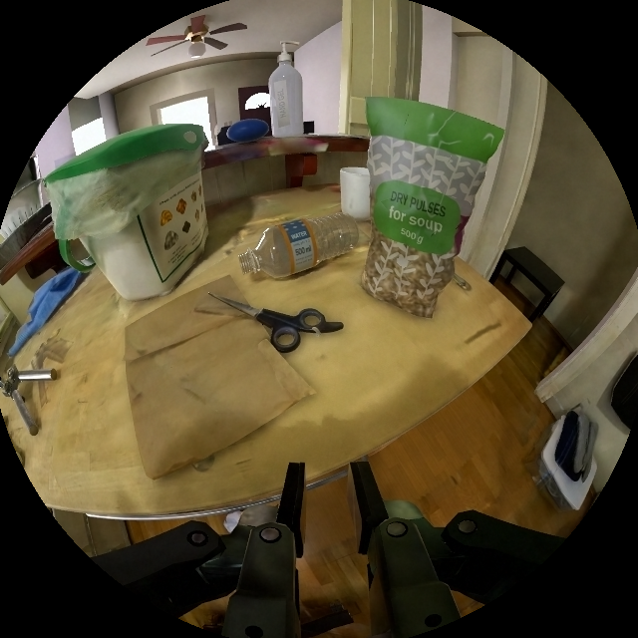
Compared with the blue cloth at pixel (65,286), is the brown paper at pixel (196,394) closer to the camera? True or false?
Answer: True
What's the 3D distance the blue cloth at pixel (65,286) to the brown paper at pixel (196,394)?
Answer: About 52.6 cm
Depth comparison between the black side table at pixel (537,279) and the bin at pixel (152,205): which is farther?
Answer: The black side table
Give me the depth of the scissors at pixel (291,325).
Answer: About 22.8 cm
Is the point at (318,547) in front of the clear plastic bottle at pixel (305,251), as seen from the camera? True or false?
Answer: False
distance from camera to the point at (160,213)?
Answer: About 21.1 cm
